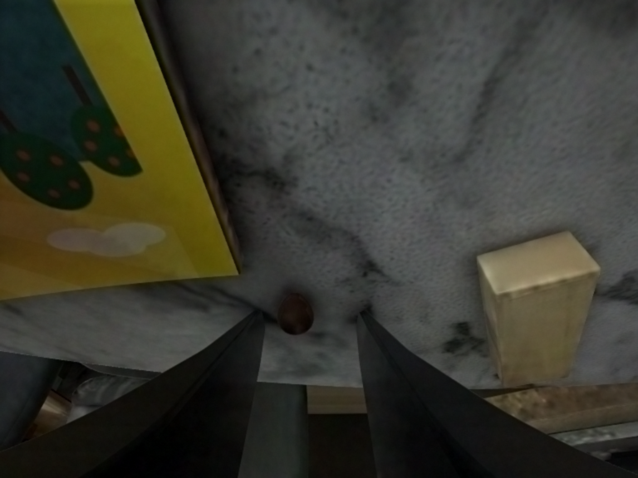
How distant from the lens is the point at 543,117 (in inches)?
2.52

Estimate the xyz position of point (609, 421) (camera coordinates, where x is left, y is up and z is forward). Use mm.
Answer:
(-305, -192, 330)

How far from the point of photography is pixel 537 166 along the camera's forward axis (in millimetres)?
72

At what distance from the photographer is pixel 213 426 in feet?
0.216

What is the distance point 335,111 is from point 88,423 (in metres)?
0.065

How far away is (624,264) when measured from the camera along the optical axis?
98mm

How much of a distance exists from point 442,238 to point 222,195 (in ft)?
0.197

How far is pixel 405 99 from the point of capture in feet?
0.199

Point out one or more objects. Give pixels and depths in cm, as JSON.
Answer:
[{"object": "small brown nut", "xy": [296, 315], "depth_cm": 10.2}]

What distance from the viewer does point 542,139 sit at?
6.7cm

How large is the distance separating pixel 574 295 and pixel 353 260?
5.9 centimetres

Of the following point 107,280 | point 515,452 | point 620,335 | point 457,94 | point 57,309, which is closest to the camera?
point 515,452

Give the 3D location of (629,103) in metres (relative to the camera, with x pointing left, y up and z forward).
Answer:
(-0.062, 0.027, 0.062)

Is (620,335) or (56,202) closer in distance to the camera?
(56,202)

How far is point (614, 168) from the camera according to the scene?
2.87 inches

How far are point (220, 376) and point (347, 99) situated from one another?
2.51 inches

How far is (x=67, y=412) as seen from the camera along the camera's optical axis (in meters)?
1.037

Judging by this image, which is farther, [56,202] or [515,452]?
[56,202]
